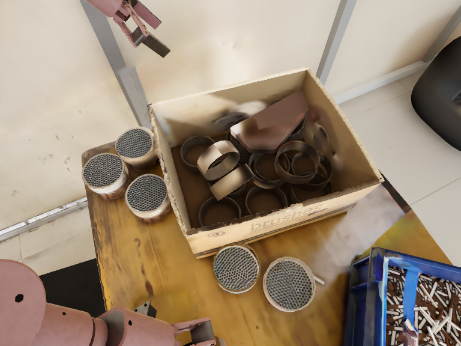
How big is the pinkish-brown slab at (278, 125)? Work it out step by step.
True size ≈ 15.7 cm
Edge pixels: (242, 145), (308, 109)
Size in pixels = √((308 − 242)² + (145 − 109)²) = 75 px
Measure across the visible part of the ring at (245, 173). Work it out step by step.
True size ≈ 8.0 cm
Edge pixels: (213, 194), (250, 169)
Size in pixels = √((250 − 213)² + (194 − 169)²) = 45 px
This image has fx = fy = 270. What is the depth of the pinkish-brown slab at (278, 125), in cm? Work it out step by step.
Depth = focal length × true size ÷ size in pixels = 270 × 15.7 ÷ 75 = 56.5 cm
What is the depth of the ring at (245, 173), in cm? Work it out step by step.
Depth = focal length × true size ÷ size in pixels = 270 × 8.0 ÷ 45 = 48.0 cm
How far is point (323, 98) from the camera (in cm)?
52.7
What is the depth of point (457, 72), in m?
1.320
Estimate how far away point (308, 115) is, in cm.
60.1
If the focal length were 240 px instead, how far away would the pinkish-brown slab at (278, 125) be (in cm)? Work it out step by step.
Depth = focal length × true size ÷ size in pixels = 240 × 15.7 ÷ 75 = 50.2 cm
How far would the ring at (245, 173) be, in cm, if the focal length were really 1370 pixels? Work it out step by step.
Depth = focal length × true size ÷ size in pixels = 1370 × 8.0 ÷ 45 = 243.6 cm
